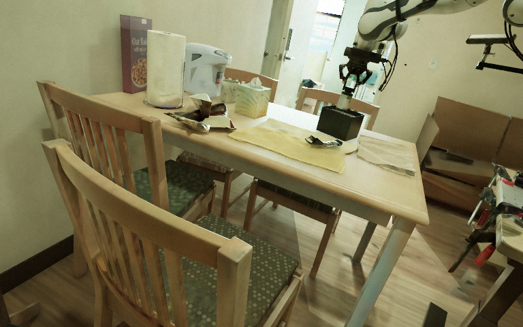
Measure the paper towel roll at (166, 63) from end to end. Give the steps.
True size: about 28.6 cm
Edges: (166, 32), (166, 106)
Apparent size = 106 - 32 = 74 px
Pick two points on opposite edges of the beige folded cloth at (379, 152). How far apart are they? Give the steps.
True size: about 22.2 cm
Edges: (357, 146), (413, 162)
Apparent size = sqrt((413 - 357)^2 + (162 - 146)^2) = 58 px
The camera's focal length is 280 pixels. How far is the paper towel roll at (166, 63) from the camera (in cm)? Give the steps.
Depth = focal length * true size / apparent size = 280 * 28.6 / 74 = 108.2 cm
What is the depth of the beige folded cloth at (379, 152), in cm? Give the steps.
Depth = focal length * true size / apparent size = 280 * 22.2 / 58 = 107.2 cm
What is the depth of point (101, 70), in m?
1.21
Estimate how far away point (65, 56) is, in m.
1.06
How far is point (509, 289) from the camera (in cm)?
86.9
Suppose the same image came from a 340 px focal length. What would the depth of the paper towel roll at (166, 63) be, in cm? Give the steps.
Depth = focal length * true size / apparent size = 340 * 28.6 / 74 = 131.4 cm
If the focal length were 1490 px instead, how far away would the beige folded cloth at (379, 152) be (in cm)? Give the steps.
Depth = focal length * true size / apparent size = 1490 * 22.2 / 58 = 570.3 cm
